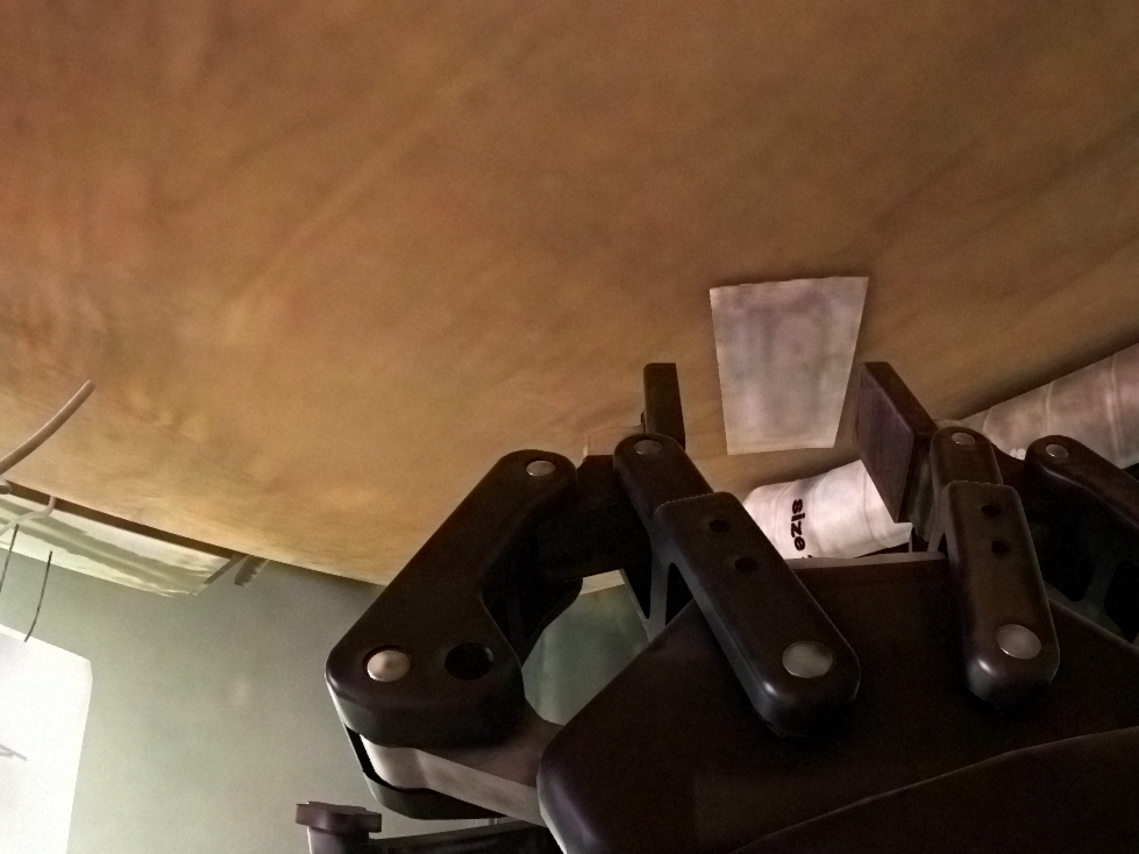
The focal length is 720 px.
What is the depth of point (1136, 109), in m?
0.105
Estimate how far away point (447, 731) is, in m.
0.075
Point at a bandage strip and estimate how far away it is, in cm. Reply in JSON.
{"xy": [788, 327], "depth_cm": 17.0}
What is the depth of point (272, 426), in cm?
22.8
